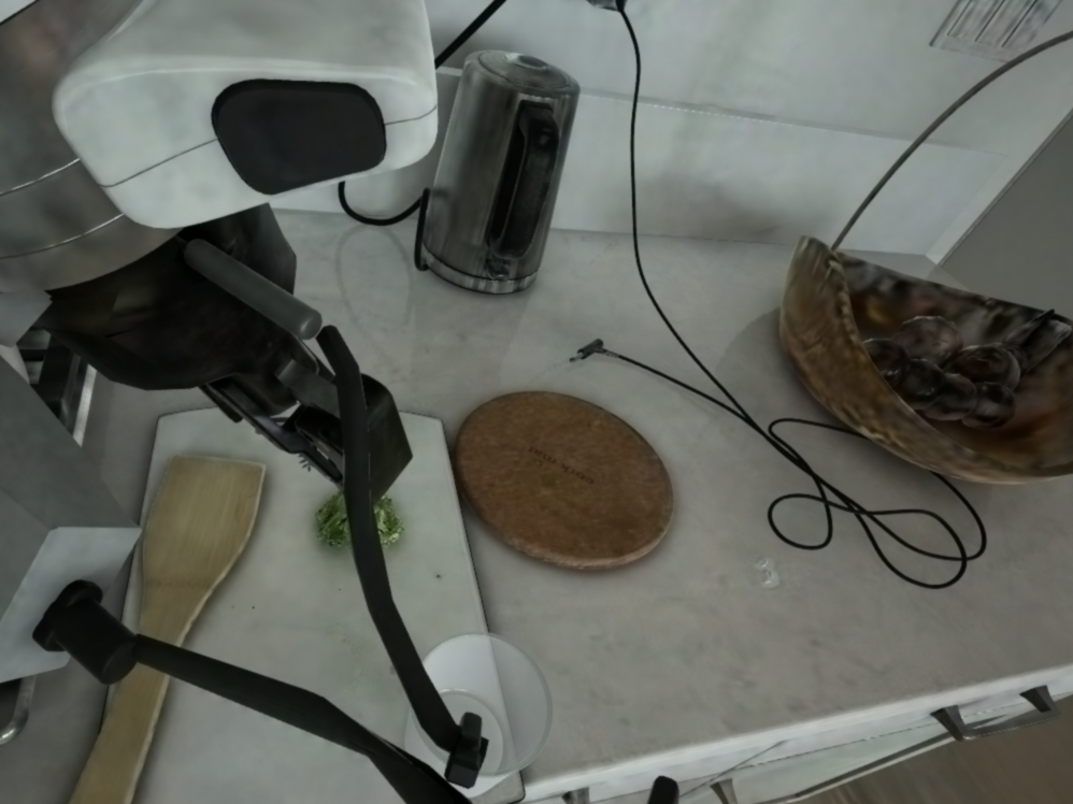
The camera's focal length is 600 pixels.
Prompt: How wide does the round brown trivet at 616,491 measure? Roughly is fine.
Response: 18cm.

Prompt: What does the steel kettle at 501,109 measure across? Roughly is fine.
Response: 12cm.

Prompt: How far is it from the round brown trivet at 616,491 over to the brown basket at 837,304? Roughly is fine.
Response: 31cm.

